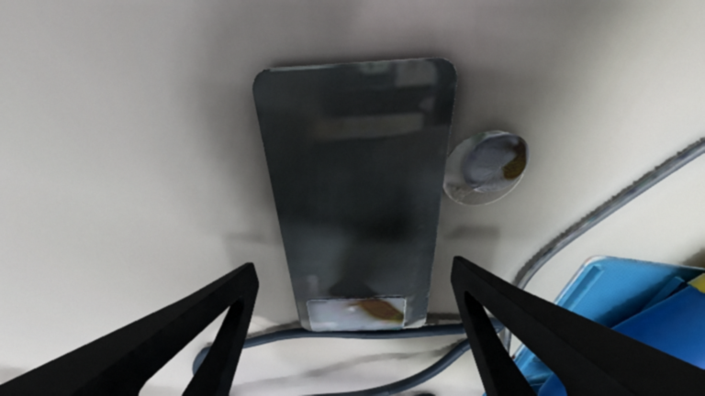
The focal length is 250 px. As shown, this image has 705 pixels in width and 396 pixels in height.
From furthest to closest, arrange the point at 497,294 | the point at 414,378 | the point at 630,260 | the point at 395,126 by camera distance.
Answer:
1. the point at 414,378
2. the point at 630,260
3. the point at 395,126
4. the point at 497,294

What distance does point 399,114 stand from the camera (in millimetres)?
95

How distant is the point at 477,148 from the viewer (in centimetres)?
9.9

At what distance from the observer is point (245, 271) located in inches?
4.19

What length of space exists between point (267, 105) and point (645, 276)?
207 millimetres

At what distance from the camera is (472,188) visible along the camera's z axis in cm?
10.8

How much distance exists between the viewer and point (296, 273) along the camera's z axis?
0.437 ft

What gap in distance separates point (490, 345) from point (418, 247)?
0.05m

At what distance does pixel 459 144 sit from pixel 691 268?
5.83 inches

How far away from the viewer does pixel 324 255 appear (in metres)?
0.13

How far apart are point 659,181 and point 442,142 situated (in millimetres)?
97

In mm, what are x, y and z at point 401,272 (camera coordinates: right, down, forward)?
(25, 39, 131)

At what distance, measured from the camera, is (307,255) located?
127 millimetres

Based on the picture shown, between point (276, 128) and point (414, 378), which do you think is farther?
point (414, 378)

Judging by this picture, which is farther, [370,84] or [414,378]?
[414,378]

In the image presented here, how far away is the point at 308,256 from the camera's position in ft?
0.42

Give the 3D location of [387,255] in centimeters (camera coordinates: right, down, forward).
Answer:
(1.8, 2.8, 12.6)
